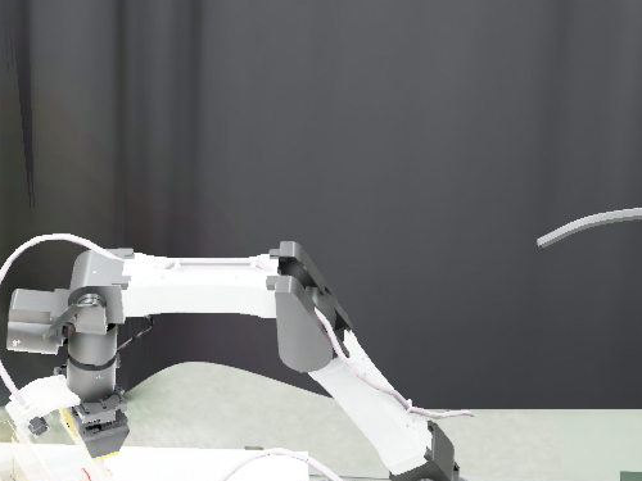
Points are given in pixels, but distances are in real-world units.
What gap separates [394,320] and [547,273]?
0.241 metres

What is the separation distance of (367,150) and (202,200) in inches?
11.27

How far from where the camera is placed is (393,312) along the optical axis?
17.652 feet

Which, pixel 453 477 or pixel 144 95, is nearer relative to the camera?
pixel 453 477

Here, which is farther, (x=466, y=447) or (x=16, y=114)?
(x=466, y=447)

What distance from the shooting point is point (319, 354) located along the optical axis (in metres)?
4.167

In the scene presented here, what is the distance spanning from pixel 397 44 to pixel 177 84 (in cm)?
33.0

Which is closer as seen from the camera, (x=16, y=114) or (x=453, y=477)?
(x=453, y=477)

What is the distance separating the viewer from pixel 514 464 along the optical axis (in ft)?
17.744

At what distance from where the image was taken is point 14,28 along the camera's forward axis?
16.426 feet

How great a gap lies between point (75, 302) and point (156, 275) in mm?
99

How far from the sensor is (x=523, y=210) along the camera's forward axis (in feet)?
17.256

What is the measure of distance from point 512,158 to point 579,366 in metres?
0.405

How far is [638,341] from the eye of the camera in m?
5.420

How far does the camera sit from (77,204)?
205.84 inches

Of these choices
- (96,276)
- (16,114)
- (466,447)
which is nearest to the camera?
(96,276)

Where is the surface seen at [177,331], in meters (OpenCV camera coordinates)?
(-0.218, 0.139, 5.496)

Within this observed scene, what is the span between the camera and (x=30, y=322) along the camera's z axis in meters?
4.200

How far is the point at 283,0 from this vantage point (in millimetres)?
5135

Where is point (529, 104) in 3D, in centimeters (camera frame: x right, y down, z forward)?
(29.8, -19.4, 515.3)

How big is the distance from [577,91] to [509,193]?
191 mm

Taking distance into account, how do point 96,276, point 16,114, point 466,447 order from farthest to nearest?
point 466,447
point 16,114
point 96,276

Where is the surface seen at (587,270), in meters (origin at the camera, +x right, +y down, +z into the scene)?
(0.394, 0.044, 5.335)
